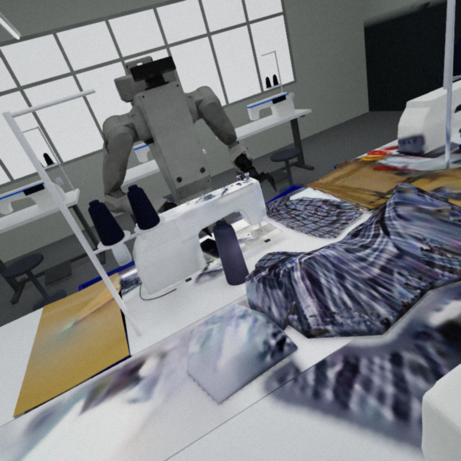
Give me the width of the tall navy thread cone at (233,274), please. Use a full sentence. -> Measured across, the tall navy thread cone at (233,274) comes to 0.074 m.
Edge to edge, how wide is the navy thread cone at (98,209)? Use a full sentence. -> A gripper closing on the navy thread cone at (98,209) needs an opening of about 0.054 m.
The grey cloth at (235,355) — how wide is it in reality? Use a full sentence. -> Edge to edge, the grey cloth at (235,355) spans about 0.255 m.
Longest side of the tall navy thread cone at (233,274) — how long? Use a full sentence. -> The length of the tall navy thread cone at (233,274) is about 0.237 m.
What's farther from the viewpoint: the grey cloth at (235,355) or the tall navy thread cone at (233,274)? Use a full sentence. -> For the grey cloth at (235,355) versus the tall navy thread cone at (233,274), the deeper object is the tall navy thread cone.
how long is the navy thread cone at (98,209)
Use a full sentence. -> The real-world length of the navy thread cone at (98,209) comes to approximately 0.124 m.
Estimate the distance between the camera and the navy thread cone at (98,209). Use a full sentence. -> From the lens, the navy thread cone at (98,209) is about 0.759 m away.
